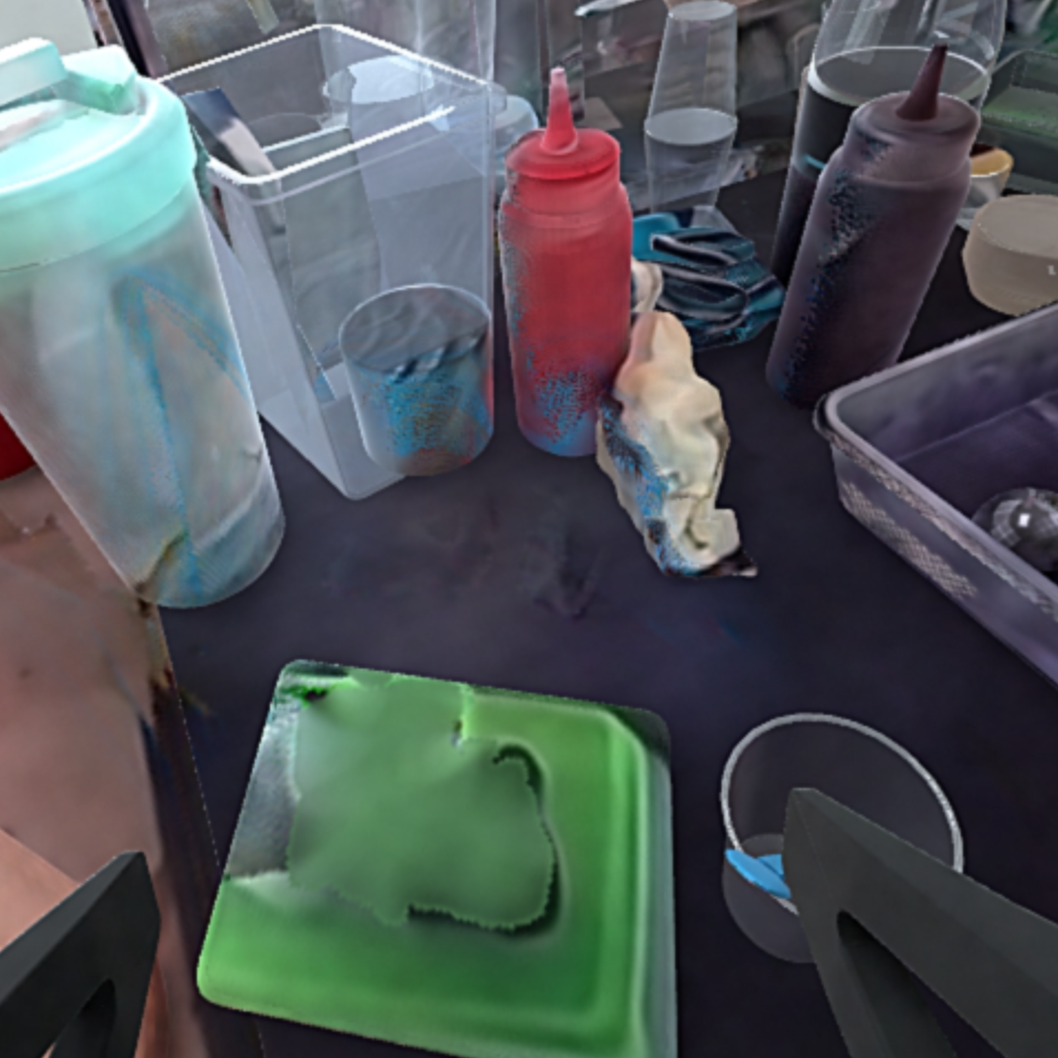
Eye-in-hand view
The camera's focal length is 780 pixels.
Query: will need to grip the green box lid at (525,955), how wide is it
Reply in plain English.
Result: I'd say 174mm.
Query: quick check: the red squeeze bottle at (592,313) or the clear overturned cup at (709,105) closer to cam? Reply in plain English.
Result: The red squeeze bottle sits closer.
Query: Grasp planning: width of the clear overturned cup at (709,105)? Reply in plain English.
Result: Probably around 51mm.
Query: How far is the mint-lidded container at (178,445) from me, looking through this camera? Reply in plain English.
Result: Somewhere near 337mm.
Query: Can you tell me whether the brown squeeze bottle at (888,149) or the green box lid at (525,955) is closer to the camera? Reply in plain English.
Result: Pretty sure it's the green box lid.
